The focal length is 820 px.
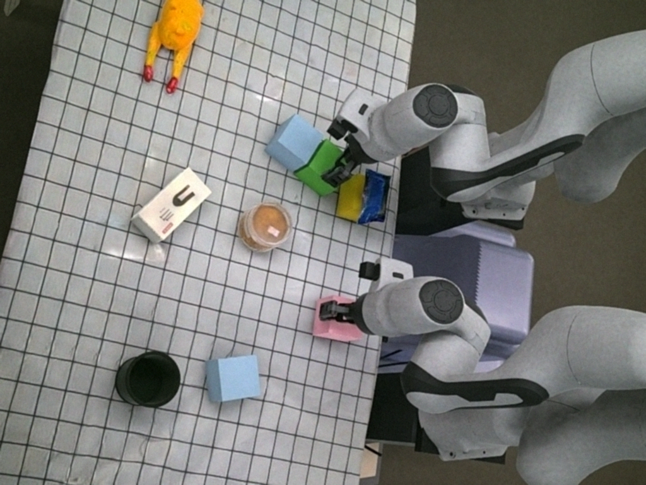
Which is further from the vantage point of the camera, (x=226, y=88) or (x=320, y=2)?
(x=320, y=2)

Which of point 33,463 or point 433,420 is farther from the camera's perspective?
point 433,420

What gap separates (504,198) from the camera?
1686 mm

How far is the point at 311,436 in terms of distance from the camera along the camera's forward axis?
1518 mm

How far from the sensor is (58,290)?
4.468 feet

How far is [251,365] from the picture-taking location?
4.634ft

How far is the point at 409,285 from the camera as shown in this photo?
4.132 ft

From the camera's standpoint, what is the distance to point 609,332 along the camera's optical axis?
104.1 cm

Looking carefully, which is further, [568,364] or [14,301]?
[14,301]

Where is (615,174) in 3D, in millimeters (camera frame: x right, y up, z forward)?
(499, 116, 1404)

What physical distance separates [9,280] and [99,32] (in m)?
0.469

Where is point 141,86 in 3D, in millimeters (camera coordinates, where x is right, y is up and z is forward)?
(-327, 281, 1485)

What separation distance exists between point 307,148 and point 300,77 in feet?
0.593

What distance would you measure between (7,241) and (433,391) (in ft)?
2.375

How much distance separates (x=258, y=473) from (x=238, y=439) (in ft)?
0.233

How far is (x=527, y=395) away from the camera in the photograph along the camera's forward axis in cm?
113.2

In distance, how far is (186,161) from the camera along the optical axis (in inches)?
59.00

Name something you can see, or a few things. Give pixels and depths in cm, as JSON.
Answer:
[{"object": "blue packet", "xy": [372, 194], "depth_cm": 154.5}, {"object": "light blue cube", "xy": [238, 379], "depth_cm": 139.8}, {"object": "white cardboard box", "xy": [179, 201], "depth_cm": 141.9}, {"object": "dark green round container", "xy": [148, 371], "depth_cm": 140.2}, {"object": "orange rubber chicken", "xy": [173, 29], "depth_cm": 146.5}]
